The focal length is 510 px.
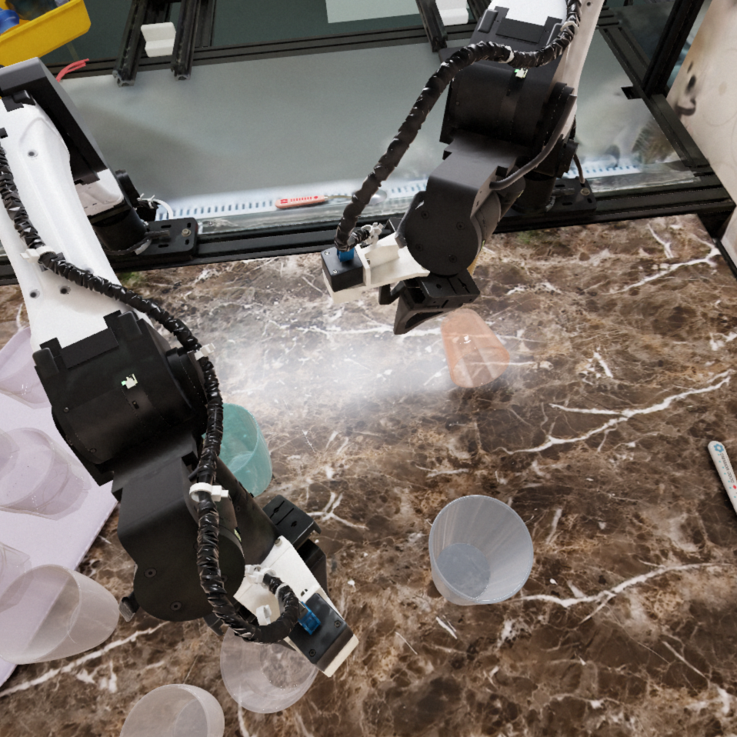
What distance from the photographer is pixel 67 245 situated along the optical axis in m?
0.319

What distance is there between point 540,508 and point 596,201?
1.672ft

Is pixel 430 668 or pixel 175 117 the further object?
pixel 175 117

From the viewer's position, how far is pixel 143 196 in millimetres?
833

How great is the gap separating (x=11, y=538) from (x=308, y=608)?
447 millimetres

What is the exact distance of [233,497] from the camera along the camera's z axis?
14.17 inches

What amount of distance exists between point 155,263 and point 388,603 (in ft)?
1.908

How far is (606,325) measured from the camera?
0.668m

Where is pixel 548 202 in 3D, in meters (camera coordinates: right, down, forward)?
(0.268, -0.247, 0.744)

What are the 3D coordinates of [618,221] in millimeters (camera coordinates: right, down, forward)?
(383, -226, 765)

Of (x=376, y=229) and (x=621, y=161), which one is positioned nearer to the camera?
(x=376, y=229)

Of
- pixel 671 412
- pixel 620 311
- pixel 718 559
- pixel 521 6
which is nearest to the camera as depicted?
pixel 521 6

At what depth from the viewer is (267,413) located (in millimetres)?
633

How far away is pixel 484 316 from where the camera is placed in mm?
686

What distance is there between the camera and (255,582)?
1.124 ft

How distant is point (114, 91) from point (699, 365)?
3.680 ft

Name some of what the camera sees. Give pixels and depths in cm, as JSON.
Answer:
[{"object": "tall blue-grey glass", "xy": [495, 557], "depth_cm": 50.4}, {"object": "frosted clear glass", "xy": [32, 611], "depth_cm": 48.6}, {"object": "pink glass", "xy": [467, 369], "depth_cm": 64.3}]

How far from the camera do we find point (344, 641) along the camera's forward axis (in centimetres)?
32.5
